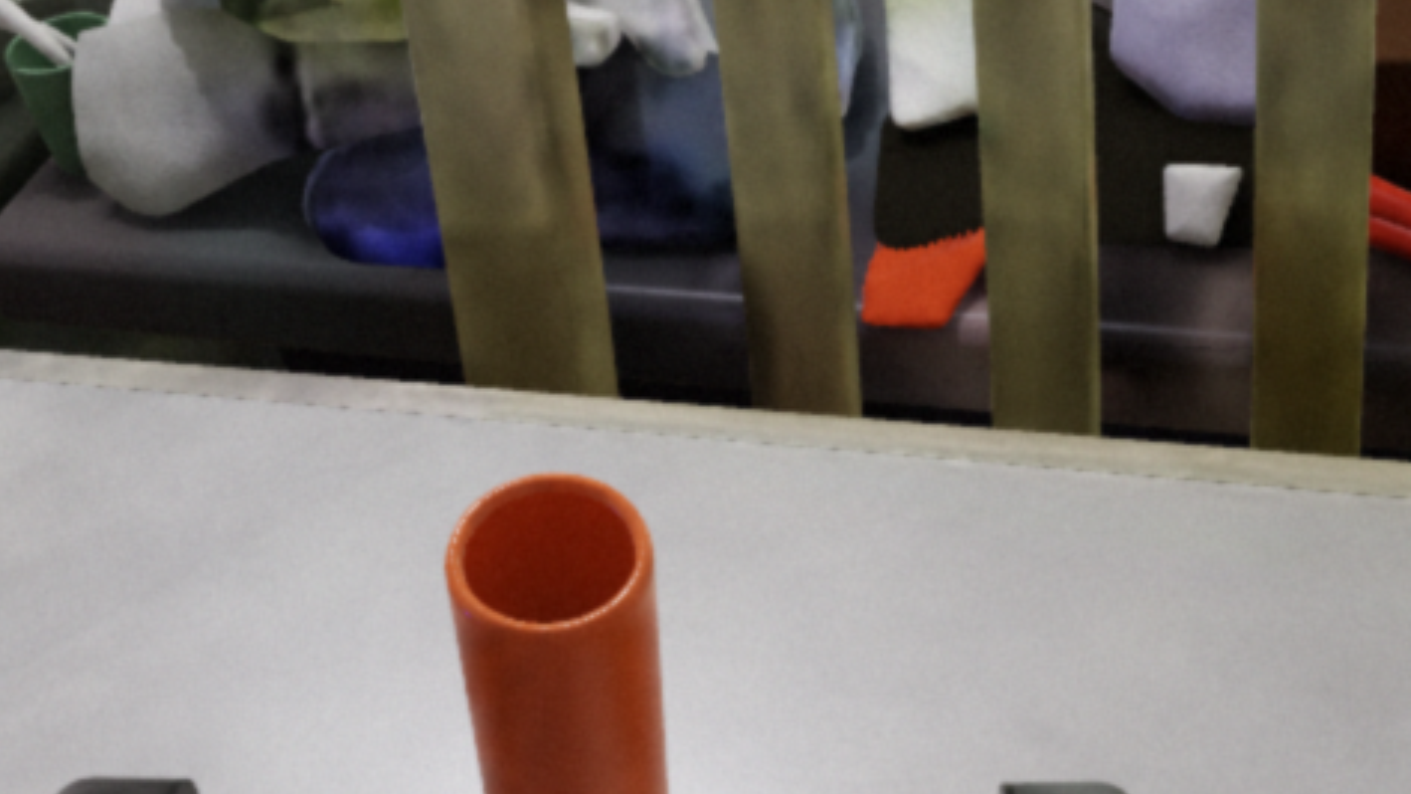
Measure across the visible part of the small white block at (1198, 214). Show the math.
Physical size ≈ 3.3 cm
Opposite edges: (1196, 244), (1202, 167)
Size in pixels = sqrt((1202 - 1196)^2 + (244 - 167)^2) = 77 px
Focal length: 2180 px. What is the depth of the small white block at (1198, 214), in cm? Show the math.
Depth = focal length * physical size / size in pixels = 2180 * 3.3 / 77 = 93.4 cm
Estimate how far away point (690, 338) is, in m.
0.984
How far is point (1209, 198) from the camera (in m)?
0.924
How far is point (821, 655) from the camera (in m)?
0.385
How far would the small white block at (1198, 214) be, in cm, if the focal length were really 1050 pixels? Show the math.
Depth = focal length * physical size / size in pixels = 1050 * 3.3 / 77 = 45.0 cm
